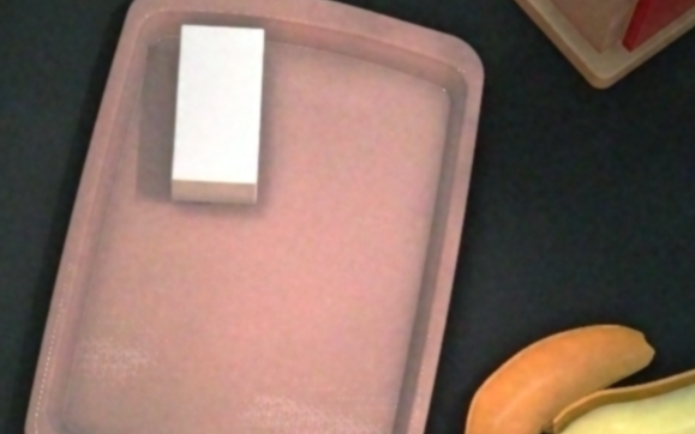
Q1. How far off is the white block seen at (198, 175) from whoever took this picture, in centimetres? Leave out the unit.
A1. 91.8

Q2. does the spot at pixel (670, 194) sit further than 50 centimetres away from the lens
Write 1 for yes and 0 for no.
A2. 1

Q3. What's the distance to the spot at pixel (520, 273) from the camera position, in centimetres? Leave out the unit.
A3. 93.6

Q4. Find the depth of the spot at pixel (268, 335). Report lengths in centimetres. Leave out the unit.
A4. 91.6

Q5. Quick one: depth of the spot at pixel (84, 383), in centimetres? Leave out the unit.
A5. 90.4

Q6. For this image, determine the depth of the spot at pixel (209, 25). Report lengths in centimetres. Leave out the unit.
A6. 96.4

